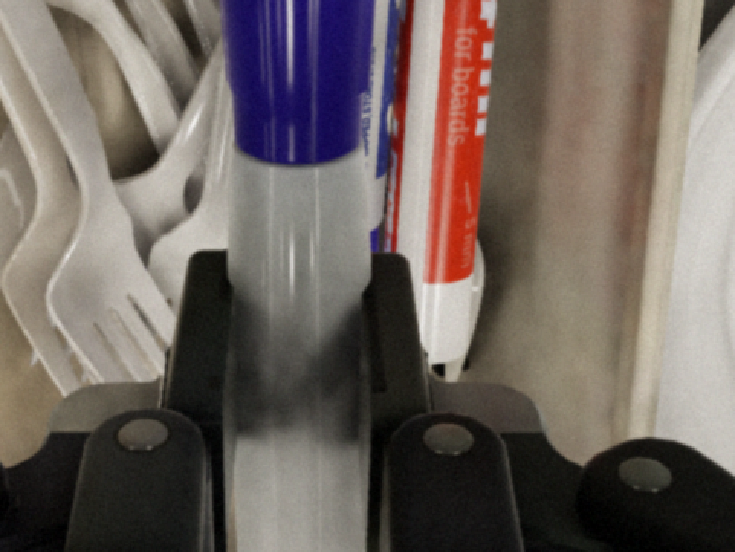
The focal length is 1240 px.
(1) Guess how far pixel (74, 315) is from the lens. Answer in cm.
Solution: 25.2 cm.
(2) Could you check if the white plastic fork at pixel (86, 276) is closer to the camera than 40 cm? (yes/no)
Solution: Yes.
(3) what is distance of pixel (252, 224) to the camera
Answer in cm.
Solution: 14.5 cm.
(4) What's the range from the camera to pixel (706, 84) in cm?
Solution: 23.1 cm.
